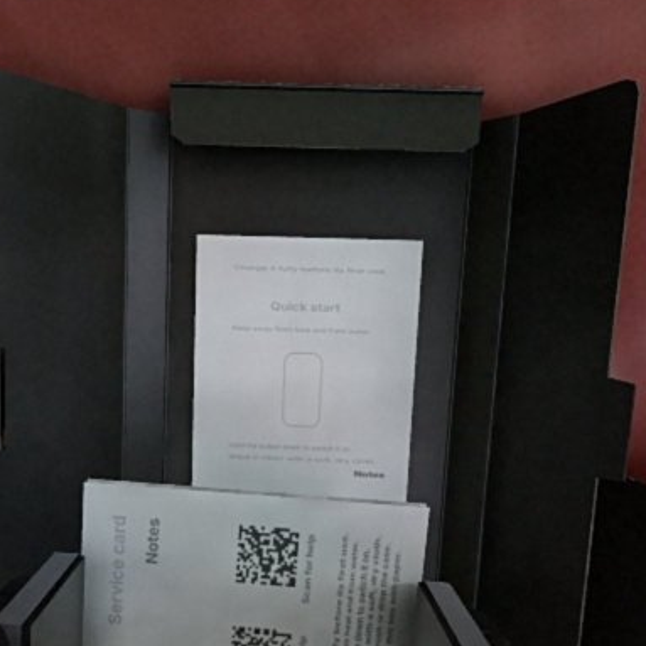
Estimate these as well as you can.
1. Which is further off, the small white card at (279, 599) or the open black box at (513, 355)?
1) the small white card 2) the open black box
2
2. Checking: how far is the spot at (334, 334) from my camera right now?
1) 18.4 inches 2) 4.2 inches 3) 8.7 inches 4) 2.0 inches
3
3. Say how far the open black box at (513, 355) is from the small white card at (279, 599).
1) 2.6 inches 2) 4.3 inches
2
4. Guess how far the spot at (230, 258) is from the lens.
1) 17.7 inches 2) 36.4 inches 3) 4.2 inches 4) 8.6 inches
4
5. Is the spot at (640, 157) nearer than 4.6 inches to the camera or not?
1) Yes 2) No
2
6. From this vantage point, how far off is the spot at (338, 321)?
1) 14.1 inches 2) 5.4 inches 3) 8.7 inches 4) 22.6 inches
3
